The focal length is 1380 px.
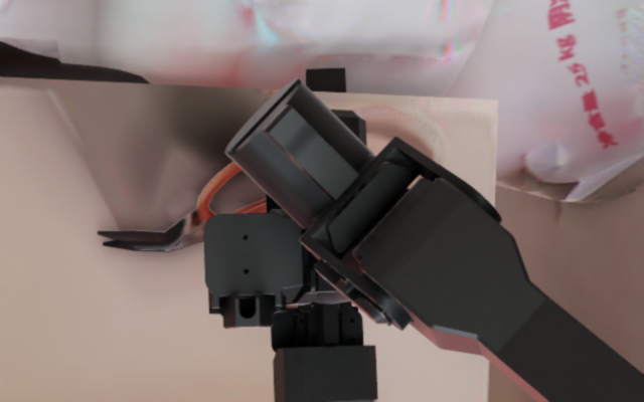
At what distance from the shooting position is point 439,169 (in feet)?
2.306

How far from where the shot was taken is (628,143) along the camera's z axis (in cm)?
136.8

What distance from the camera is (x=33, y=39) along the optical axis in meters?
1.056

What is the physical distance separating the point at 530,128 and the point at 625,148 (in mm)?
162

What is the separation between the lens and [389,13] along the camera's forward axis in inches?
41.48

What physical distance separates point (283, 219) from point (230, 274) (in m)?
0.044

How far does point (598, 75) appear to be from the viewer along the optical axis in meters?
1.237

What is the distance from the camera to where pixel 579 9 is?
113.7 centimetres

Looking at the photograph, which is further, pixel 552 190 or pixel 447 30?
pixel 552 190

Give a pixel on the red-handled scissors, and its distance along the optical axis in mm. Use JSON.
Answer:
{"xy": [176, 237], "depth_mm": 1019}

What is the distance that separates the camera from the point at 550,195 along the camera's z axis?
1.395 metres

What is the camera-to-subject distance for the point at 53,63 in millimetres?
1272

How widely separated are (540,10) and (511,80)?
0.086 m

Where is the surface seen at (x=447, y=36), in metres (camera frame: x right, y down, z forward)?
(0.097, -0.128, 1.068)

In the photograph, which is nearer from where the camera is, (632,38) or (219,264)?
(219,264)

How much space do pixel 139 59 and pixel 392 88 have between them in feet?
0.659

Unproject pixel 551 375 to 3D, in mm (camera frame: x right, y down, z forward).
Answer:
(109, 82, 650)

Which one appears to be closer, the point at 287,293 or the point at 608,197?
the point at 287,293
